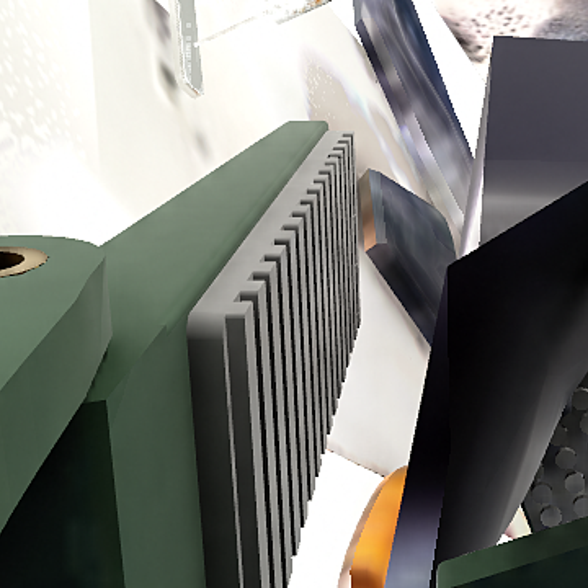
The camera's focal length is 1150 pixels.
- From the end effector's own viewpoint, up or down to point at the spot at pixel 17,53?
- Up
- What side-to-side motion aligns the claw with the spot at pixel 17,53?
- 84mm left
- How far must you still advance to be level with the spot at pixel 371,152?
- 267mm
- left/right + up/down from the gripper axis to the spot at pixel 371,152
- 34mm left and 37mm down
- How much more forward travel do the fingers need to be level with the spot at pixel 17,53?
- 86mm
